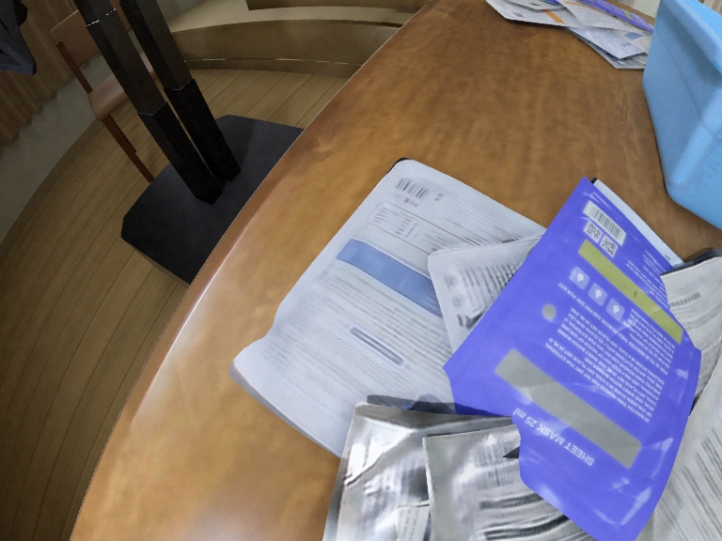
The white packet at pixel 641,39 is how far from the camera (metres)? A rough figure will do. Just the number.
0.28
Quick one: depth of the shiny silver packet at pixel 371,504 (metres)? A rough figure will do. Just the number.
0.12
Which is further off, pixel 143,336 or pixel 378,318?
pixel 143,336
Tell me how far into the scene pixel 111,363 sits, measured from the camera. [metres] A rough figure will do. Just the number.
1.00
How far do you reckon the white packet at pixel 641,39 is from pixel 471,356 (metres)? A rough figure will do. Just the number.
0.51
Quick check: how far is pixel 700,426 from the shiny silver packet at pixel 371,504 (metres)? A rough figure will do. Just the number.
0.17
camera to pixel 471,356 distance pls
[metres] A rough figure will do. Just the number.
0.15
